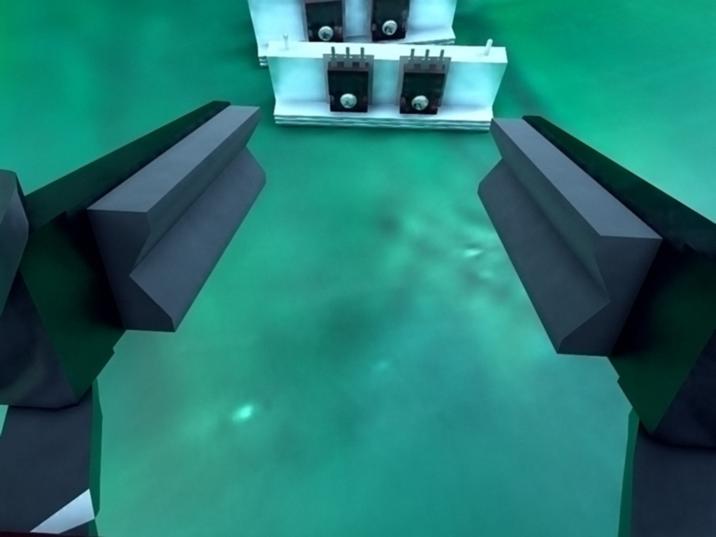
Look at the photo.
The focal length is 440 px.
**Question:** What depth would a depth sensor at the camera report for the spot at x=159, y=447, in inches?
**Answer:** Approx. 5.3 in

**Question:** What depth would a depth sensor at the camera report for the silver heat sink bar @ x=337, y=98, in inches?
**Answer:** Approx. 7.1 in

**Question:** What depth would a depth sensor at the camera report for the spot at x=44, y=424, in inches?
**Answer:** Approx. 2.1 in

**Question:** What depth would a depth sensor at the camera report for the spot at x=538, y=468, in inches?
**Answer:** Approx. 5.2 in

**Question:** What depth would a depth sensor at the camera report for the spot at x=395, y=361, in inches?
**Answer:** Approx. 5.8 in

**Question:** What depth would a depth sensor at the camera report for the spot at x=67, y=98, in inches?
**Answer:** Approx. 7.9 in

**Question:** Estimate how far from the lens the spot at x=310, y=105 is. [inches]
**Answer:** Approx. 7.4 in

**Question:** How much is the distance from the silver heat sink bar @ x=337, y=98 to the spot at x=219, y=86, in inches?
**Answer:** Approx. 2.4 in

